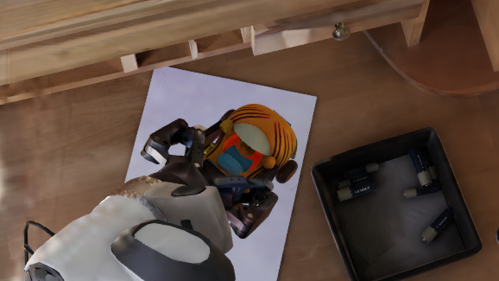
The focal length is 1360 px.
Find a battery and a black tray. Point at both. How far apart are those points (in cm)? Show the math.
Battery: pixel (432, 233), depth: about 168.8 cm
Black tray: pixel (372, 231), depth: about 170.4 cm
Gap across the image: about 7.4 cm
Depth gap = 170.4 - 168.8 = 1.6 cm
Straight-line distance = sqrt(gap across the image^2 + depth gap^2) = sqrt(7.4^2 + 1.6^2) = 7.6 cm
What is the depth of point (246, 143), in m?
1.42
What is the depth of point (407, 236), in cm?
170.1
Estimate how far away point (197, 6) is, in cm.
139.8
